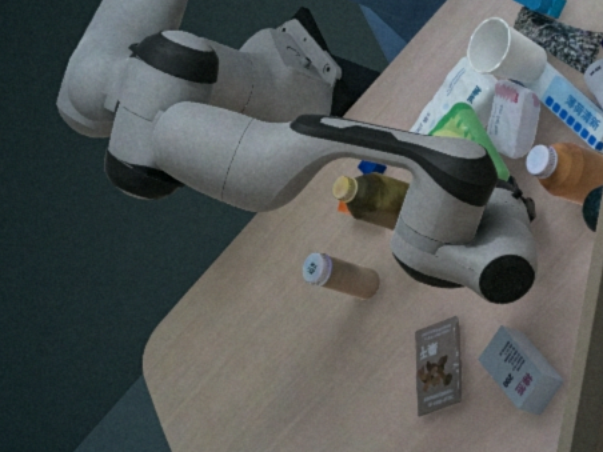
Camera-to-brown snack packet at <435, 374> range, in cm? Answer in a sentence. The estimated depth of the brown snack packet at <435, 374> from the camera is 398 cm.
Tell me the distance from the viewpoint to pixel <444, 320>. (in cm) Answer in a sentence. The distance between the lens and pixel <444, 320> is 400 cm.
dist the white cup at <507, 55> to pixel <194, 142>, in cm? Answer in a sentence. Measured point to point, the white cup at <507, 55> and pixel <194, 142> are 46 cm apart.
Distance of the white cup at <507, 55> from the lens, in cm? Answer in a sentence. The white cup at <507, 55> is at a depth of 389 cm.
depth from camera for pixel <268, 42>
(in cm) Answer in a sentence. From the viewpoint of this photo, pixel <268, 42> is 431 cm away.
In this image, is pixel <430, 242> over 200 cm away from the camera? Yes
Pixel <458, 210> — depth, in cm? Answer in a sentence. In this image, the depth of pixel <458, 210> is roughly 364 cm.
